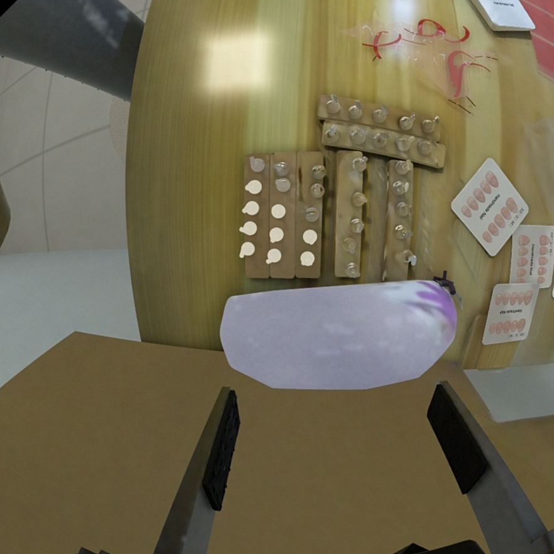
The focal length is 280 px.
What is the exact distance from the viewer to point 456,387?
8.62 inches

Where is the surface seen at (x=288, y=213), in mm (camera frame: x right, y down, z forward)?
(10, -55, 242)

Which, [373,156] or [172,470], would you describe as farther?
[373,156]

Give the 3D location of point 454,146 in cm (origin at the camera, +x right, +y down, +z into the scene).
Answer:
(16.4, -12.8, 21.1)

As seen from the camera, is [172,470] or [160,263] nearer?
[172,470]

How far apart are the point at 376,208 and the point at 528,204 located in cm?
18.0

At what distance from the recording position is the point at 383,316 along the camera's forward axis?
0.601ft

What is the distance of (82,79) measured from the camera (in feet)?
1.074

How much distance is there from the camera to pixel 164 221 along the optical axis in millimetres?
267

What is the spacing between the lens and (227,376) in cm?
25.1

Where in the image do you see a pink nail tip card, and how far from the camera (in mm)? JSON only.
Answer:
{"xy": [490, 215], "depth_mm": 219}

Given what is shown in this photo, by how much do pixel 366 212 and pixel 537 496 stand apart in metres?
0.270

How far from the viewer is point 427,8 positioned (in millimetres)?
171

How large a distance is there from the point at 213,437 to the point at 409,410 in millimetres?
177

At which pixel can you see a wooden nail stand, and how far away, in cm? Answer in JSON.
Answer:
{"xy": [257, 271], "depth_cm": 25.9}

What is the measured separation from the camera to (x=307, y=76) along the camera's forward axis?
21.4 centimetres

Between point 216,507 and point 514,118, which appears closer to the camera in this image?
point 216,507

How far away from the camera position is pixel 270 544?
99mm

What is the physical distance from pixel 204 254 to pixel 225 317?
75 mm
